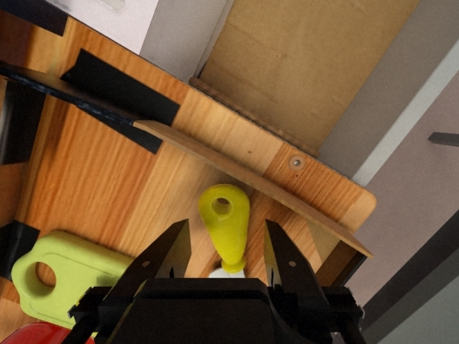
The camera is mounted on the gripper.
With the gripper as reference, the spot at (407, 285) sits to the right.
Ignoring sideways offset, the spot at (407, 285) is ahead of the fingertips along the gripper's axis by 0.051 m.
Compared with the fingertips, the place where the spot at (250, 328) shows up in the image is lower.
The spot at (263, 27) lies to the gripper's right.
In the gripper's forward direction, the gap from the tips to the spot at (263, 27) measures 0.119 m.
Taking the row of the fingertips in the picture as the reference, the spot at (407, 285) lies below it.
